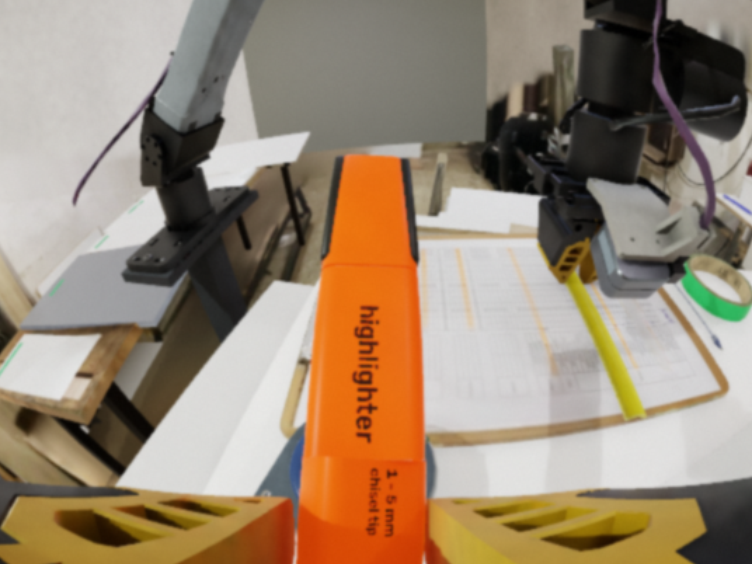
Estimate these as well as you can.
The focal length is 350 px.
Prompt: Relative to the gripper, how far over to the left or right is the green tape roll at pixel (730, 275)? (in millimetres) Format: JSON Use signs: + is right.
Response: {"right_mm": 389}

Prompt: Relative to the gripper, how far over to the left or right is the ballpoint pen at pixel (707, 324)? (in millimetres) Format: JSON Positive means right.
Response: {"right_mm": 287}

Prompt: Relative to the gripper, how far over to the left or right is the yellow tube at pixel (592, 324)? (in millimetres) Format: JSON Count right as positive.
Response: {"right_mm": 168}

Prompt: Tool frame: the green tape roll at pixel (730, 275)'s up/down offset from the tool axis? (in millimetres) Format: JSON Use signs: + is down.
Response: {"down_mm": -70}

